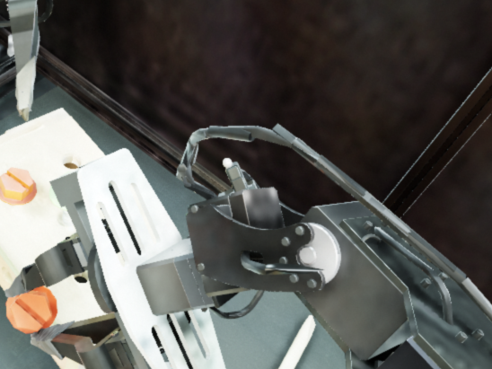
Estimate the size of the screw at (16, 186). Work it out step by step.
Actual size ≈ 3.0 cm
Endpoints: (0, 200), (30, 176)
Size in pixels = √((30 - 0)² + (200 - 176)²) = 38 px
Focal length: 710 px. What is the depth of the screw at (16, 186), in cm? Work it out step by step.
Depth = focal length × actual size / size in pixels = 710 × 3.0 / 38 = 56.1 cm
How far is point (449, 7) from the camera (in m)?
0.519
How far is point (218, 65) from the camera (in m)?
0.692
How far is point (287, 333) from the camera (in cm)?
69.8
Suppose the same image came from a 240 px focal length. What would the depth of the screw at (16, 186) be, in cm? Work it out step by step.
Depth = focal length × actual size / size in pixels = 240 × 3.0 / 38 = 18.9 cm
